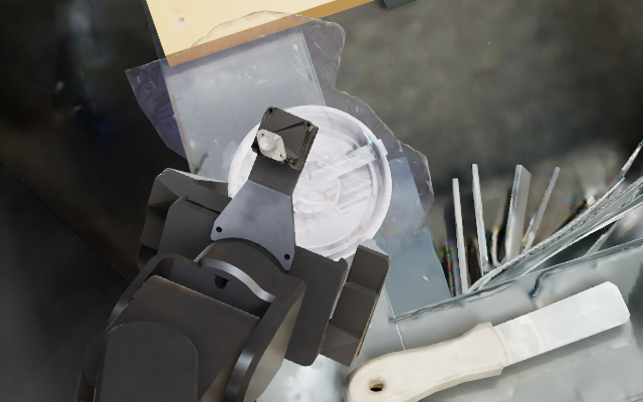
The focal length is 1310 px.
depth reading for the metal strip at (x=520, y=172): 113cm
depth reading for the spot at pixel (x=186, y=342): 59cm
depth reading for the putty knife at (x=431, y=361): 81cm
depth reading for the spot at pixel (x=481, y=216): 111cm
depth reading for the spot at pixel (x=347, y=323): 73cm
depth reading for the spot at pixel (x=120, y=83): 190cm
